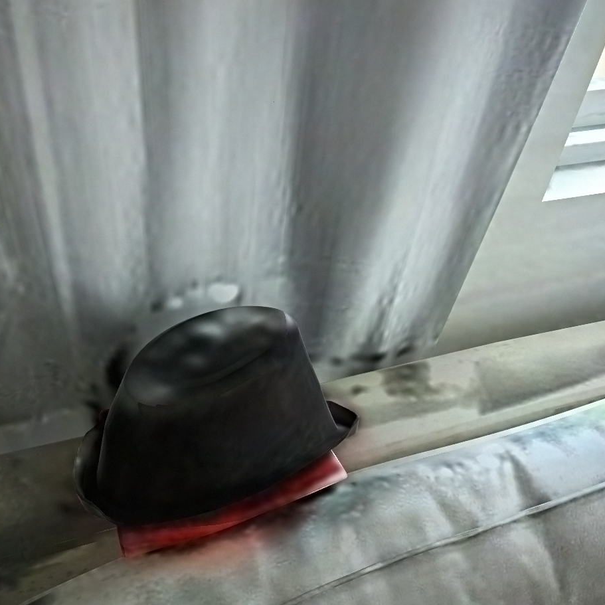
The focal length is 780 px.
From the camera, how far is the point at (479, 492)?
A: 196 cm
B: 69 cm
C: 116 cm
B
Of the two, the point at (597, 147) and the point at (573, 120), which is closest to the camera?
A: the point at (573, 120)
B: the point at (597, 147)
A
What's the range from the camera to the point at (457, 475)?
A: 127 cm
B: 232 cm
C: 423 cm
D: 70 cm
D
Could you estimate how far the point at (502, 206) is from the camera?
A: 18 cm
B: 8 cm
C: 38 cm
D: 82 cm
D
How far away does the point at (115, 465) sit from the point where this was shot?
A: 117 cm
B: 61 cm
B
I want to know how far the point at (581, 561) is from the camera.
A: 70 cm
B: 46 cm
A
